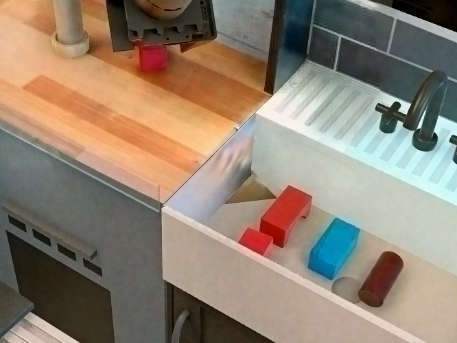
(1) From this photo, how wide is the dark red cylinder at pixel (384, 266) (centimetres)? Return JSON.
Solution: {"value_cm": 2.6}
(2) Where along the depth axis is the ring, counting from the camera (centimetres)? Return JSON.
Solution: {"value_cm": 88.5}
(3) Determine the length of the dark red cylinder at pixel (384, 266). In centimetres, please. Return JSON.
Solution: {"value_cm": 6.0}
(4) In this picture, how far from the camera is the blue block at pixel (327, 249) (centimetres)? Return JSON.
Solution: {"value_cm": 79.5}
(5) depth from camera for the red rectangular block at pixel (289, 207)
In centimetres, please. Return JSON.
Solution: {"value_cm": 83.4}
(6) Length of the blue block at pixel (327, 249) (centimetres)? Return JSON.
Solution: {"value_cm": 6.2}
